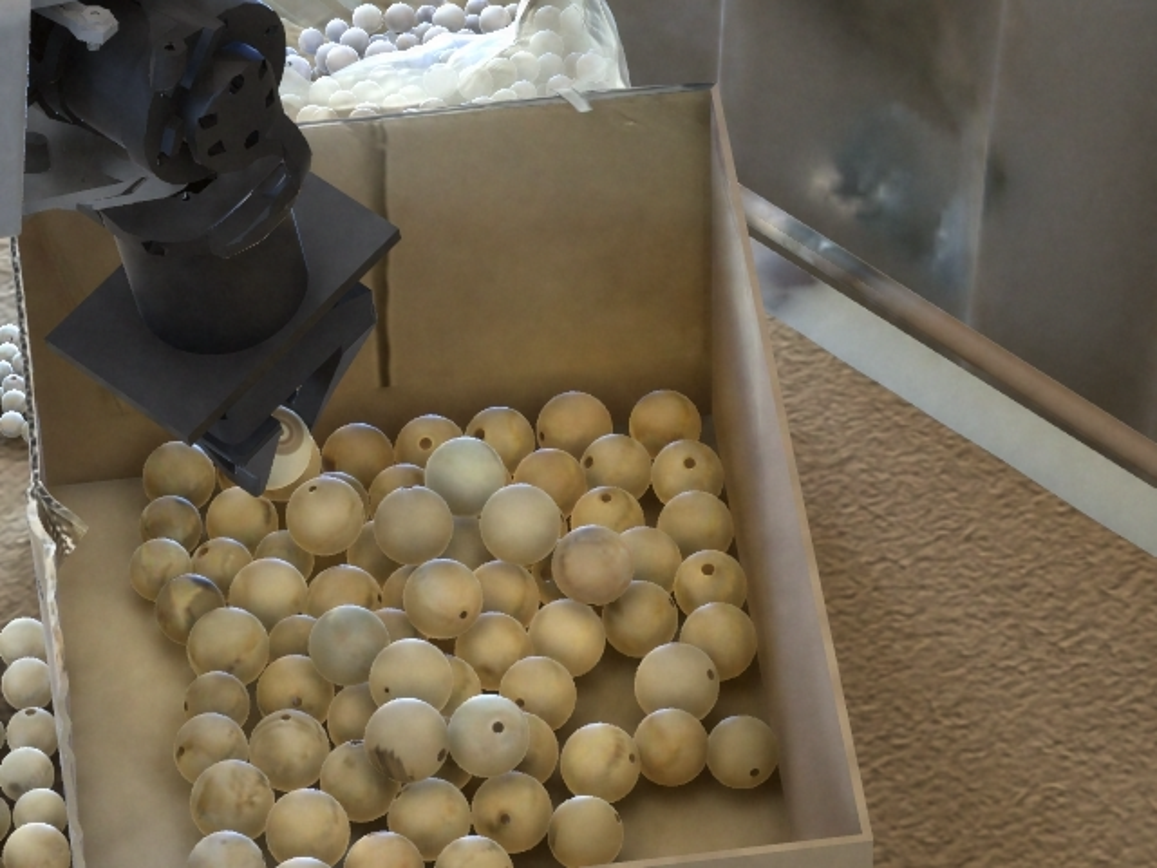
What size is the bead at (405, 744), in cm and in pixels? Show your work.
Physical size ≈ 3.0 cm
Endpoints: (405, 698), (405, 783)
Apparent size = 783 - 698 = 85 px
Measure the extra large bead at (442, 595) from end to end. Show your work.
Physical size ≈ 2.9 cm
Endpoints: (442, 559), (442, 638)
Apparent size = 638 - 559 = 79 px
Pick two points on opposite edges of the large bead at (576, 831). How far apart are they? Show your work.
Physical size ≈ 2.7 cm
Endpoints: (548, 831), (623, 831)
Apparent size = 623 - 548 = 75 px
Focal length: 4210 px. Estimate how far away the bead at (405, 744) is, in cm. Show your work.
Distance = focal length * physical size / apparent size = 4210 * 3.0 / 85 = 148.6 cm
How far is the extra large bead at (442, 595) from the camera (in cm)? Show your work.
Distance = focal length * physical size / apparent size = 4210 * 2.9 / 79 = 154.5 cm
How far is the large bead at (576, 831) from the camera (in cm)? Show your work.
Distance = focal length * physical size / apparent size = 4210 * 2.7 / 75 = 151.6 cm
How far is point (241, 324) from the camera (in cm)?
134.8
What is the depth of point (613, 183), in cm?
159.0
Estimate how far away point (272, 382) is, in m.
1.370
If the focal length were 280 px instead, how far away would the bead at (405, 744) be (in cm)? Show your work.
Distance = focal length * physical size / apparent size = 280 * 3.0 / 85 = 9.9 cm
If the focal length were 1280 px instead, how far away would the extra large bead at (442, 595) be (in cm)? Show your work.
Distance = focal length * physical size / apparent size = 1280 * 2.9 / 79 = 47.0 cm
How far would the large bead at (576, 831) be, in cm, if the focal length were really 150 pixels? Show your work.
Distance = focal length * physical size / apparent size = 150 * 2.7 / 75 = 5.4 cm
